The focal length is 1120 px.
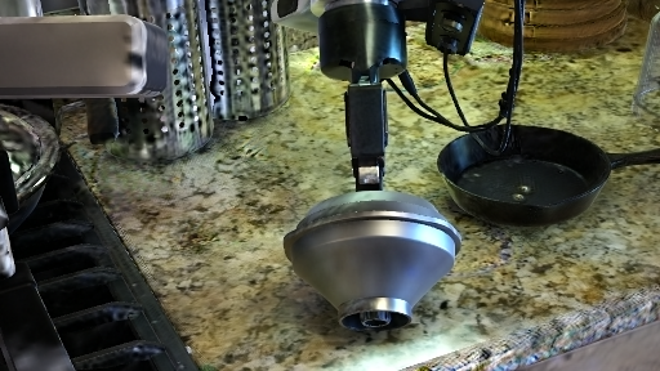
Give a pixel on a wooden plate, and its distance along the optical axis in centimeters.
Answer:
[574, 45], 134.9 centimeters

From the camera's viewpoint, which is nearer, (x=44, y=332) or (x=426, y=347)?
(x=44, y=332)

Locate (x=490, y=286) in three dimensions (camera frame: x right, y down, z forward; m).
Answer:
(0.132, 0.083, 0.921)

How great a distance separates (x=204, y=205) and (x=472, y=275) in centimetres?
27.6

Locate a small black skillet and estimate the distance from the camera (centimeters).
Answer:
(560, 191), 104.6 centimeters

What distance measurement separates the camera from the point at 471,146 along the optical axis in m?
1.10

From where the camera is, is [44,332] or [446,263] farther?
[446,263]

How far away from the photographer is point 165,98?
3.664 feet

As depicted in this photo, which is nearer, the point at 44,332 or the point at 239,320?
the point at 44,332

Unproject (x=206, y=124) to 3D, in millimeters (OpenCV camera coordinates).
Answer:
(-128, -64, 1169)

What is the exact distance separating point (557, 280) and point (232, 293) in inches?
10.57

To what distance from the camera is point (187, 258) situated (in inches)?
38.71

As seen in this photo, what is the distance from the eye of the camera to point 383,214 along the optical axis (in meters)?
0.81

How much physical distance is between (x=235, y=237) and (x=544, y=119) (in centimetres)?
38.3

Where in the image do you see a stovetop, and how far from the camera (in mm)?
[93,231], 1002 mm

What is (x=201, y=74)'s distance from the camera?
1.14m

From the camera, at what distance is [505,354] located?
85.5 centimetres

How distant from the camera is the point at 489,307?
2.937 feet

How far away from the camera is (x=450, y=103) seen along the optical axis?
4.074ft

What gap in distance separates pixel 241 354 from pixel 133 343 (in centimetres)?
8.3
